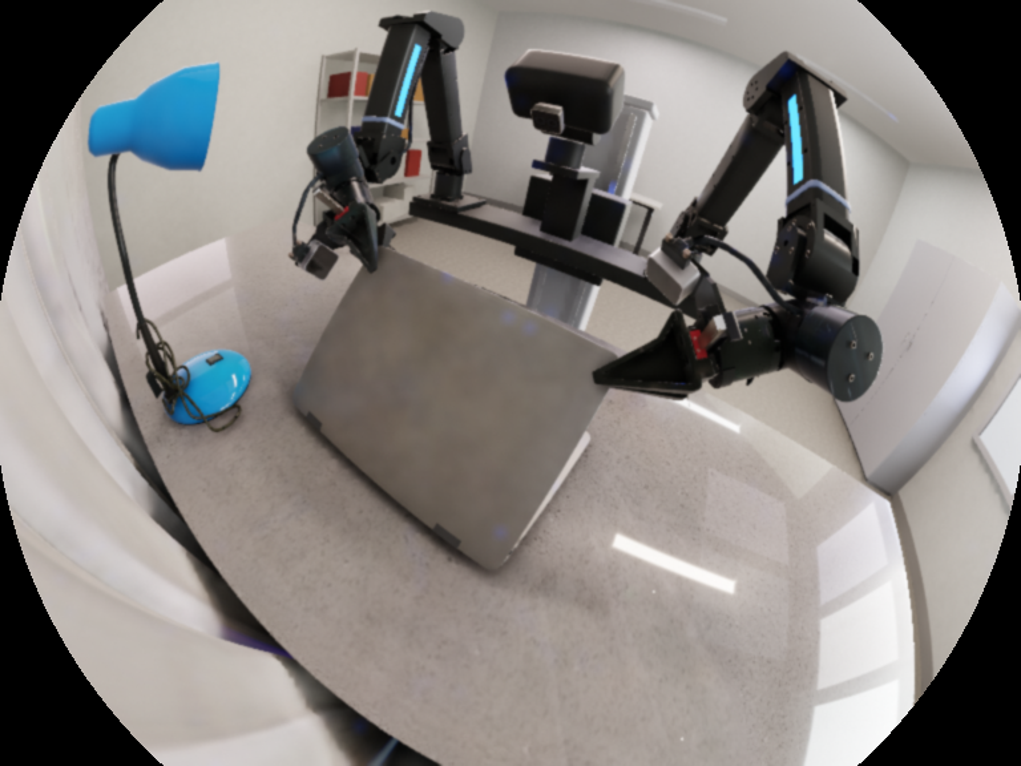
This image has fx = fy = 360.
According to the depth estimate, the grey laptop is 11.6 in from the camera.
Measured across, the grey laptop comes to 8.3 in.
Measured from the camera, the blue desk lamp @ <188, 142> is 7.1 in away.
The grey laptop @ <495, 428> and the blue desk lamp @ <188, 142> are 16.2 in apart.
